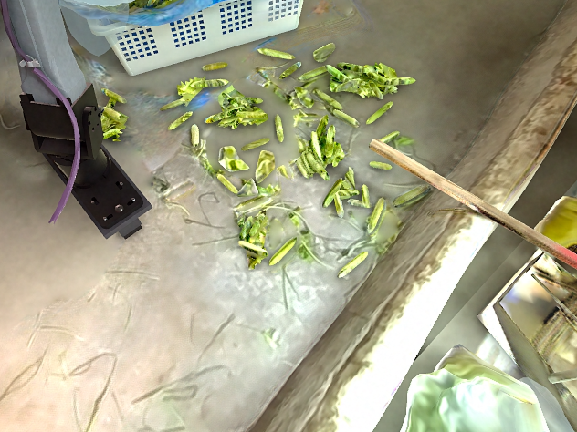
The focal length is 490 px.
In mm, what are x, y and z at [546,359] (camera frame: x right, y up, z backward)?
(437, -243, -836)

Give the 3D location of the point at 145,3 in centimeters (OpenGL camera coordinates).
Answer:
(-27.4, 40.9, -94.4)

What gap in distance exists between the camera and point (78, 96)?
0.620 metres

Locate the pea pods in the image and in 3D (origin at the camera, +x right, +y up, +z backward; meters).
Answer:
[320, 150], at (0.065, 0.130, -0.982)

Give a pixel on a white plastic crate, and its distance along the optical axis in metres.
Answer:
(286, 15), 1.089 metres

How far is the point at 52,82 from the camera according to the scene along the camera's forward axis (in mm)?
584

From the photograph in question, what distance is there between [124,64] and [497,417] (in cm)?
93.9

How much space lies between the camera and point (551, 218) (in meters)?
0.886

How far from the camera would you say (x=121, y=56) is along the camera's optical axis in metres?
1.017

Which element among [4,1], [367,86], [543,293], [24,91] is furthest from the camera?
[367,86]

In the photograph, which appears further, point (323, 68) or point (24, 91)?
point (323, 68)

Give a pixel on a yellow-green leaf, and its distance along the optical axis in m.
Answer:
[262, 171], 0.979 m

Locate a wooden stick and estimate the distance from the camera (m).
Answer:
[447,188], 0.818 m

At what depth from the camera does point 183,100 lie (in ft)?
3.420

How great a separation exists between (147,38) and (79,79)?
42.4 centimetres

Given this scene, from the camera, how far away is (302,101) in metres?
1.053

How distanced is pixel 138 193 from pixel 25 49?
0.781 feet

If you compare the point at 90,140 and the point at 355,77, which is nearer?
the point at 90,140

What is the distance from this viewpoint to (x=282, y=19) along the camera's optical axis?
1.099 m

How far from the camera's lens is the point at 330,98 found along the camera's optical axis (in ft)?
3.444

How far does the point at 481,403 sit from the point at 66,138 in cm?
63.9
